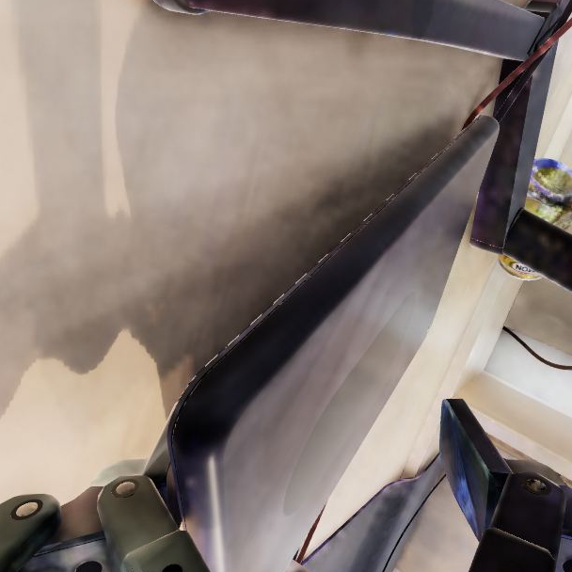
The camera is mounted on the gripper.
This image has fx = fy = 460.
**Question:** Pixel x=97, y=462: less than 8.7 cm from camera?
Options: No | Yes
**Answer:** No

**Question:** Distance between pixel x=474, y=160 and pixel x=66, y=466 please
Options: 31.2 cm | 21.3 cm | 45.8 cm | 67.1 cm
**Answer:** 21.3 cm

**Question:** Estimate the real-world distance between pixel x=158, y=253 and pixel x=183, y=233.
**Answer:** 0.9 cm

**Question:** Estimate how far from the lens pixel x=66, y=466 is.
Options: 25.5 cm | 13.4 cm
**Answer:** 13.4 cm

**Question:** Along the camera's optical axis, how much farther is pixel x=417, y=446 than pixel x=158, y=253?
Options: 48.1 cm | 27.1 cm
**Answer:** 48.1 cm

